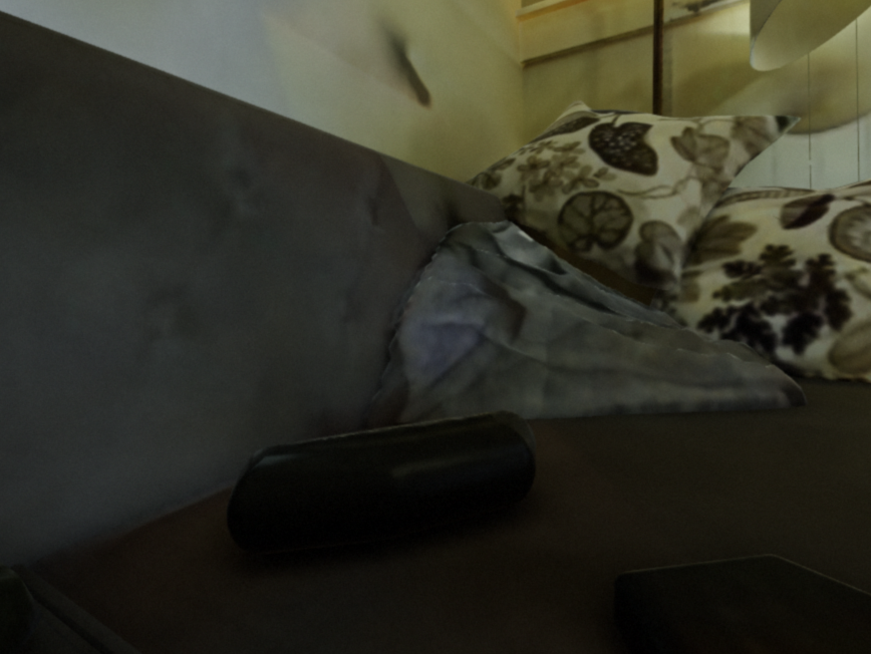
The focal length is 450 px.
<question>In the real world, how long is the dark elongated block?</question>
<answer>12.9 cm</answer>
<question>distance camera the floral pillow seen at (808, 261)</question>
<answer>57.6 cm</answer>
<question>From this vantage point, how far off is the dark elongated block?</question>
<answer>18.8 cm</answer>
